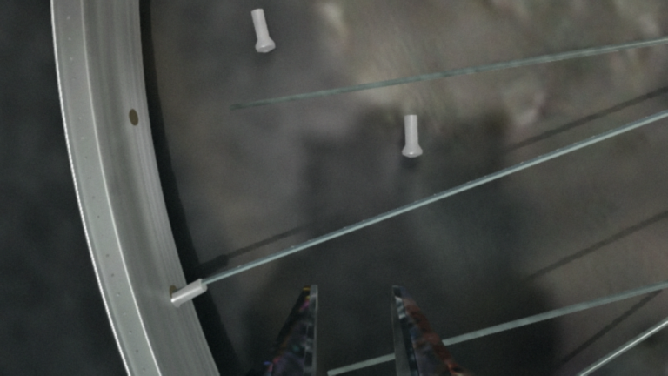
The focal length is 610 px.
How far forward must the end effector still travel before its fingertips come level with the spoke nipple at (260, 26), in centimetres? 8 centimetres along the approach axis.
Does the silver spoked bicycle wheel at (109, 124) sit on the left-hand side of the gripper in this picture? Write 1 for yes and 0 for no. 1
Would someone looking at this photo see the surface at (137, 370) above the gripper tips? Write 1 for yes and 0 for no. 0.
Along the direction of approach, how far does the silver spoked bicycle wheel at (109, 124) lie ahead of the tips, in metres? Around 0.05 metres to go.
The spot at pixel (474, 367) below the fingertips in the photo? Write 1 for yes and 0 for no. 1.
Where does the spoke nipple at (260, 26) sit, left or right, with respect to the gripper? The answer is left.
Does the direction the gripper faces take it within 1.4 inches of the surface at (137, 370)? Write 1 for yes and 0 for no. 0
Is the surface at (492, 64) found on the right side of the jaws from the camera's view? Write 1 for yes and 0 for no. 1
